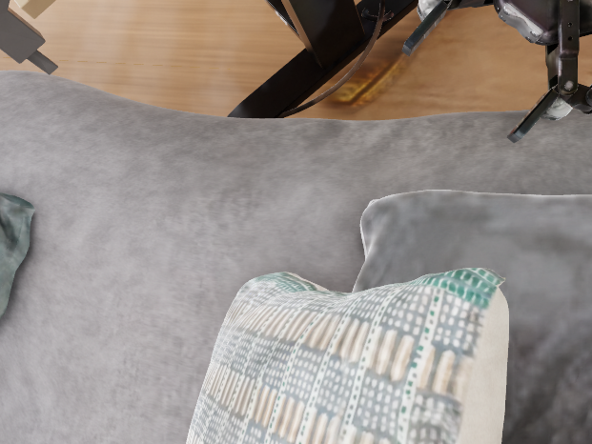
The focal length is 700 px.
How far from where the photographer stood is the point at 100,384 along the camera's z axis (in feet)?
2.85

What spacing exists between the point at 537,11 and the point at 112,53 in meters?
1.27

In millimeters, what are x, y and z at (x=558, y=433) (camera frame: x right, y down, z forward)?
(190, 154, 515)

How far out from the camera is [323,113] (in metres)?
1.40

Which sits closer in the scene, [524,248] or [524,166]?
[524,248]

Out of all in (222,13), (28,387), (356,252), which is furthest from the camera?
(222,13)

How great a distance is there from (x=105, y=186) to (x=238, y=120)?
0.681ft

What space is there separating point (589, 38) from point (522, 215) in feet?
2.80

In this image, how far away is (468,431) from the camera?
1.341 ft

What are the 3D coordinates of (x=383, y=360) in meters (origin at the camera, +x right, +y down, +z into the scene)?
(0.054, 0.085, 0.432)

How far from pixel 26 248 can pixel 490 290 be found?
0.68m

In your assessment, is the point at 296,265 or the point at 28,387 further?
the point at 28,387

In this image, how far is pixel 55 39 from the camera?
1.62 metres

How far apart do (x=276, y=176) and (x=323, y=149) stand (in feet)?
0.25

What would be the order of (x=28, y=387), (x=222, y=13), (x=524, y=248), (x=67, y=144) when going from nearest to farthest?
(x=524, y=248) < (x=28, y=387) < (x=67, y=144) < (x=222, y=13)

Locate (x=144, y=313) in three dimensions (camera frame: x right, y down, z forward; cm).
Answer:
(-18.7, 11.4, 86.9)

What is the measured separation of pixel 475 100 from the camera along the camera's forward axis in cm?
132.9

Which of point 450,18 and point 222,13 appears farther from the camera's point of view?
point 222,13

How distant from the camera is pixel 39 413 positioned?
0.89 meters

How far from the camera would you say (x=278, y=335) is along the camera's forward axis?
1.811 feet

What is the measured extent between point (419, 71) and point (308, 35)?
0.32m

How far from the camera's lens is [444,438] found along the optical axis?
16.02 inches

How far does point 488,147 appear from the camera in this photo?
2.853ft
